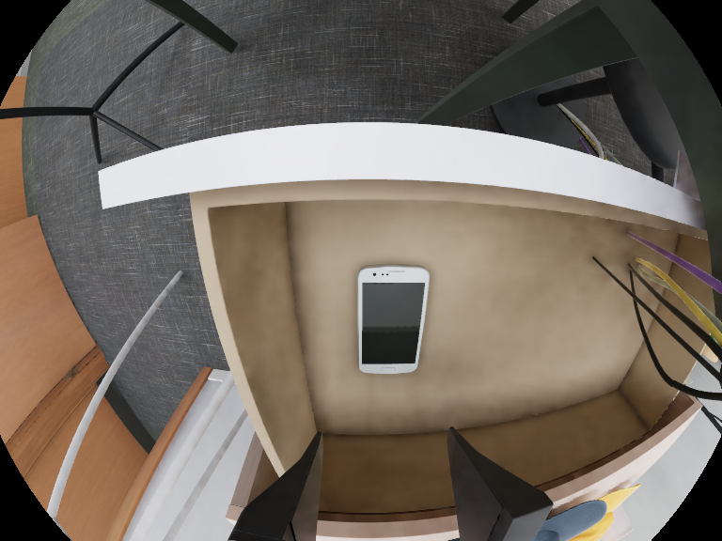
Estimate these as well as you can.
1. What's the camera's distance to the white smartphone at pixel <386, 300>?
Looks like 255 mm.
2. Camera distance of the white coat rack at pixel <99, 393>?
The white coat rack at pixel <99, 393> sits about 322 mm away.
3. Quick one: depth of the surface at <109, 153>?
Close to 628 mm.
